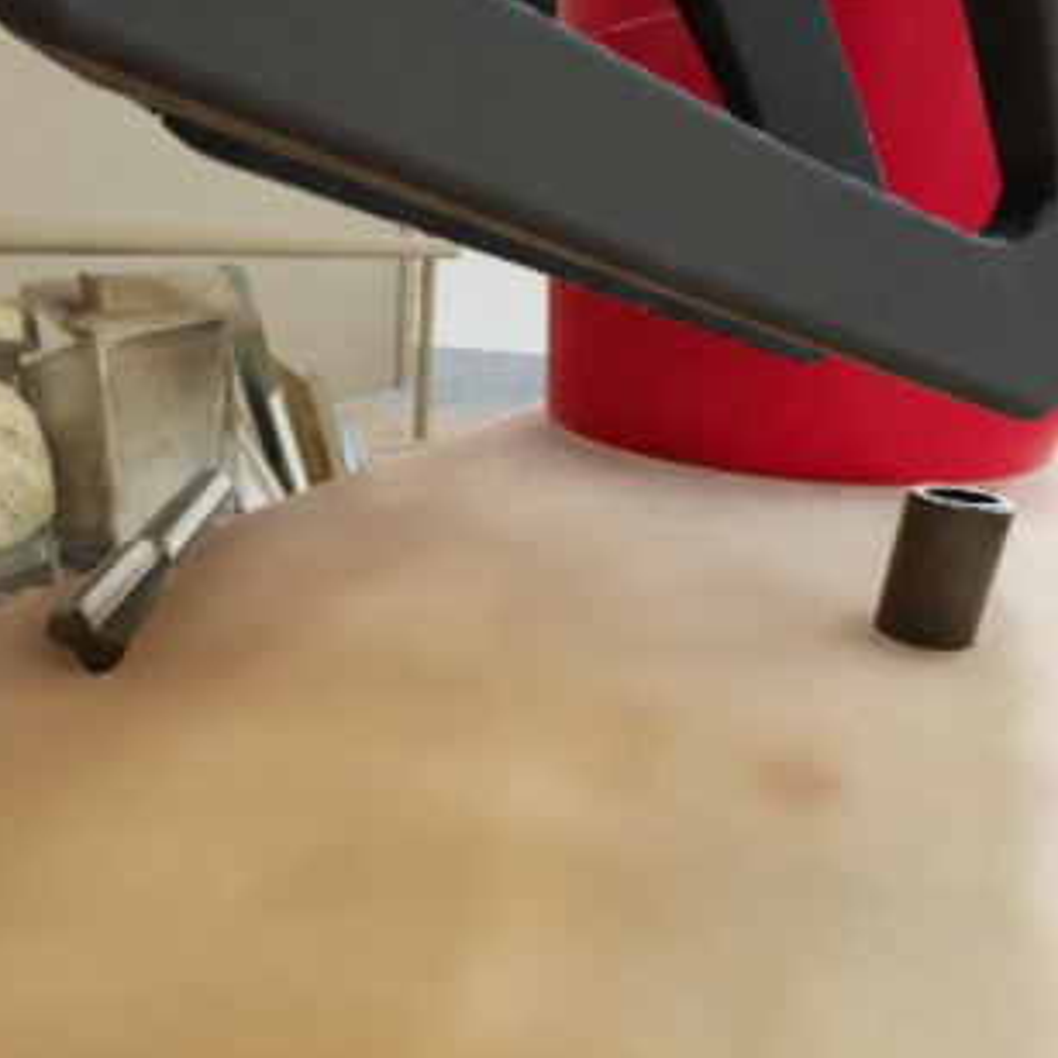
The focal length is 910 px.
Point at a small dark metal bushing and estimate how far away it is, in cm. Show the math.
Location: (973, 525)
Endpoints: (919, 647), (964, 489)
Apparent size = sqrt((964 - 919)^2 + (647 - 489)^2) = 164 px
True size: about 1.7 cm
Distance from the camera = focal length * true size / apparent size = 910 * 1.7 / 164 = 9.4 cm
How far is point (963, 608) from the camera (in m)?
0.089
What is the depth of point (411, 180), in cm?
5.1
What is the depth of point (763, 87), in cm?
9.4
